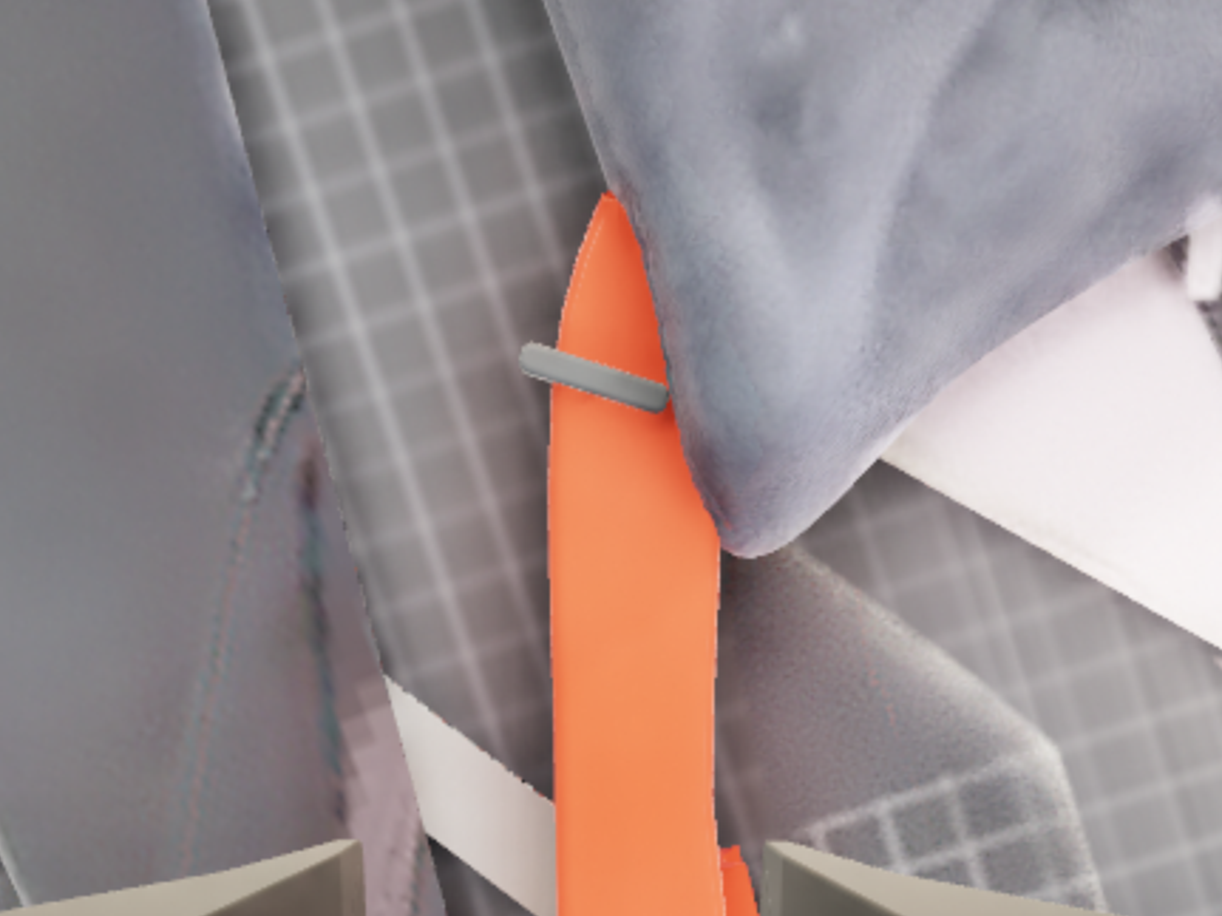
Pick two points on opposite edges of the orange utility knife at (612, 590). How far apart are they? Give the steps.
Real size ≈ 2.2 cm
Opposite edges: (550, 595), (719, 584)
Size in pixels = √((719 − 550)² + (595 − 584)²) = 169 px
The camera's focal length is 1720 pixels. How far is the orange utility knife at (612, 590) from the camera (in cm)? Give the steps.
Distance = focal length × real size ÷ size in pixels = 1720 × 2.2 ÷ 169 = 22.4 cm
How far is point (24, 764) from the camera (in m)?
0.242
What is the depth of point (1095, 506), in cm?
24.1
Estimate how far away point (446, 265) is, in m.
0.241
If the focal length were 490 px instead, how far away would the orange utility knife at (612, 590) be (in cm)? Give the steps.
Distance = focal length × real size ÷ size in pixels = 490 × 2.2 ÷ 169 = 6.4 cm
